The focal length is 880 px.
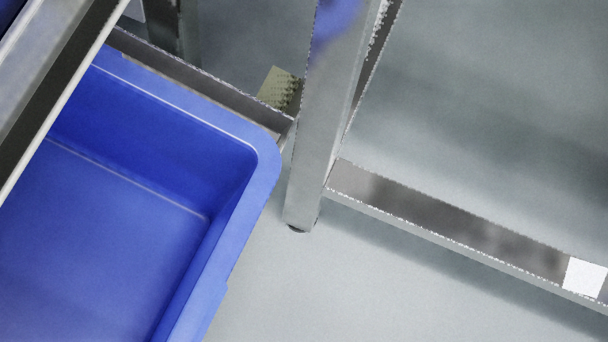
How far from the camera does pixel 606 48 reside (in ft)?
3.631

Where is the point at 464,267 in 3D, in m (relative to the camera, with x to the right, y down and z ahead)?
(0.180, 0.109, 0.990)

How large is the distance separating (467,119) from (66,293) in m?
0.532

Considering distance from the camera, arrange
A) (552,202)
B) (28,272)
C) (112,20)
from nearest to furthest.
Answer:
(112,20) < (28,272) < (552,202)

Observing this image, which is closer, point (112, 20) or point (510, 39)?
point (112, 20)

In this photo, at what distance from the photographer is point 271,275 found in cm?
96.9

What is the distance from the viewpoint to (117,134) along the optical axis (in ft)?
2.350

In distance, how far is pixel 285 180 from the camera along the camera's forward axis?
1.010m

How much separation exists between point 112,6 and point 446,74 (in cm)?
77.6

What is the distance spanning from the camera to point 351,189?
2.733 feet

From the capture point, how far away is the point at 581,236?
3.328ft

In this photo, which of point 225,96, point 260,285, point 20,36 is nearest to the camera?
point 20,36

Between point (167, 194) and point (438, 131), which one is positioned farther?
point (438, 131)

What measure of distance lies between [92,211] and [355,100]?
27.5cm

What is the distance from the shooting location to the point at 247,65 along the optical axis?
3.474 ft

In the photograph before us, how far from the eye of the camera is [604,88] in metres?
1.086

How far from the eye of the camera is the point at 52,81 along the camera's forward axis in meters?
0.329

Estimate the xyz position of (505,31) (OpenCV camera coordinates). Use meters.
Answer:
(0.252, -0.175, 1.104)

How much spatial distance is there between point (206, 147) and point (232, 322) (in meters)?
0.332

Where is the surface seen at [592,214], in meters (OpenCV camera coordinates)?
(0.335, 0.050, 1.025)

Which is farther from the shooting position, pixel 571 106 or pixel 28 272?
pixel 571 106

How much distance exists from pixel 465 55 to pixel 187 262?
49.2 centimetres

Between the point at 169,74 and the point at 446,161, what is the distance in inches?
14.24
